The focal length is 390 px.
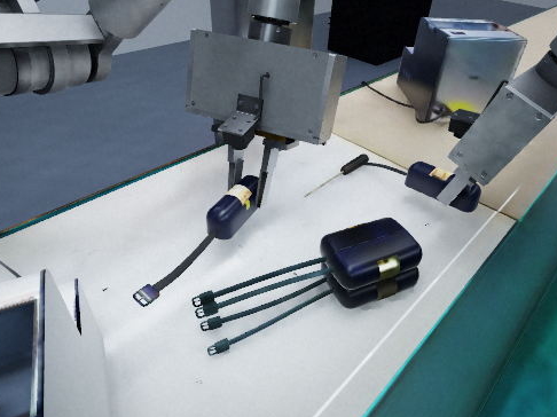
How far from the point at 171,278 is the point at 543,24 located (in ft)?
5.174

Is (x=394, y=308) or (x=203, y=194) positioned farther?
(x=203, y=194)

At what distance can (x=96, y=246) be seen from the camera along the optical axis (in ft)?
1.408

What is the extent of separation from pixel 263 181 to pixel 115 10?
0.231 metres

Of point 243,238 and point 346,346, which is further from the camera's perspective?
point 243,238

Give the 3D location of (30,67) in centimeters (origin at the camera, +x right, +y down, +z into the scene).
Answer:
(-25.2, -14.5, 40.2)

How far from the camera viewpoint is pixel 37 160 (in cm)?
198.8

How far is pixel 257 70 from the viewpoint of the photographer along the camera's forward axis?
36.7 cm

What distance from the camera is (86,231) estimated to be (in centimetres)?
44.6

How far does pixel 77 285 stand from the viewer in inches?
11.24

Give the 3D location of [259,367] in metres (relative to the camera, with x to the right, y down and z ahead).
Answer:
(-0.015, 0.130, 0.328)

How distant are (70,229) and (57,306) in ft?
0.867

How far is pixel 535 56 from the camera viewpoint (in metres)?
1.010

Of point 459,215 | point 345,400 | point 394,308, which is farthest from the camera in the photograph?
point 459,215

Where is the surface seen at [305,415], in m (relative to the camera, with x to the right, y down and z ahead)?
(0.021, 0.154, 0.300)

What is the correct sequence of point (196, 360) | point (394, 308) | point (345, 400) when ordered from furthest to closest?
point (394, 308), point (196, 360), point (345, 400)

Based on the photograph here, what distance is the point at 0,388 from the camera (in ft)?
0.690

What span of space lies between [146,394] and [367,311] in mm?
201

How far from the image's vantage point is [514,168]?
57.2 cm

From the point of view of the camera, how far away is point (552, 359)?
0.349 metres

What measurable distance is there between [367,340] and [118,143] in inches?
81.77

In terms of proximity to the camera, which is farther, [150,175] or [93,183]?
[93,183]

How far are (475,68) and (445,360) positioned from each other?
48.3cm
